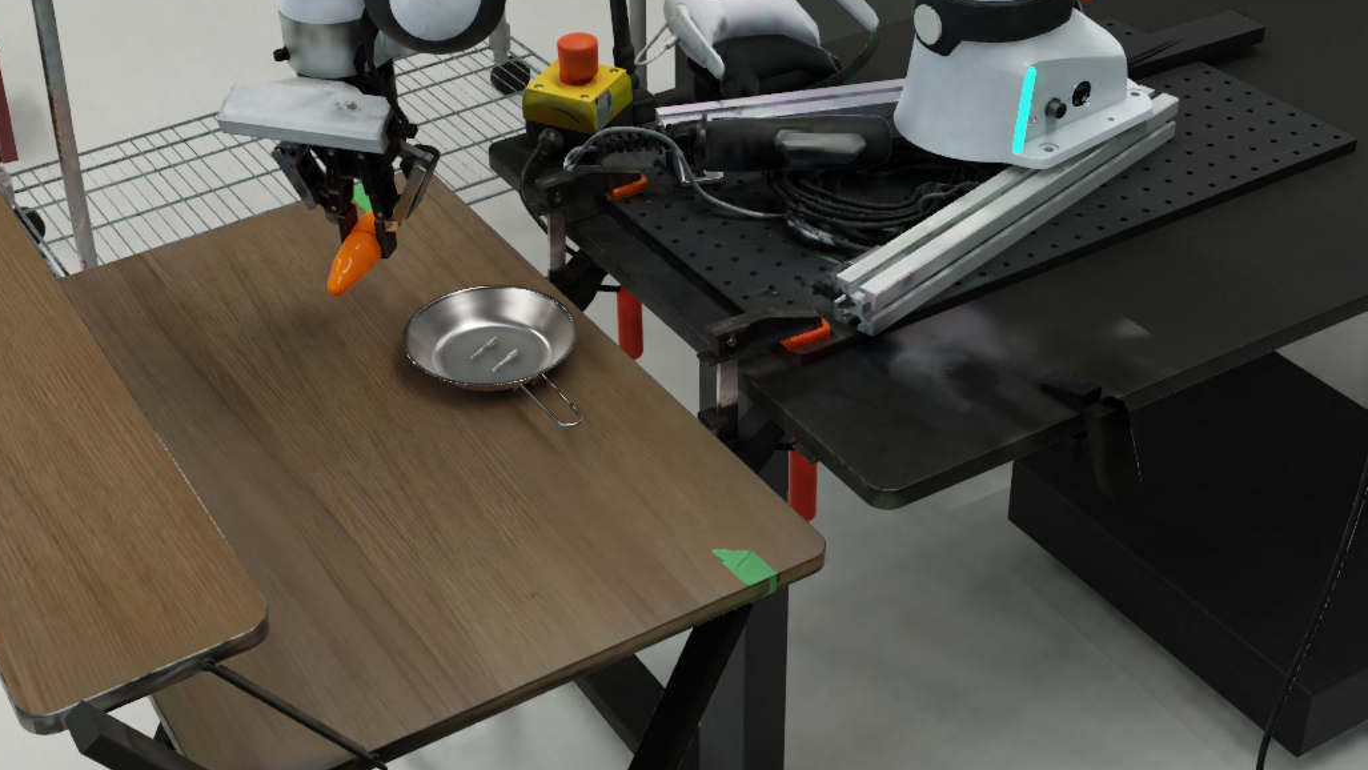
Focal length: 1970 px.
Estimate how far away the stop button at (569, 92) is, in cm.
184.6
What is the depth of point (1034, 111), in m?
1.633
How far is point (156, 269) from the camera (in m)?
1.695
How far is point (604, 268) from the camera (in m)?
1.668
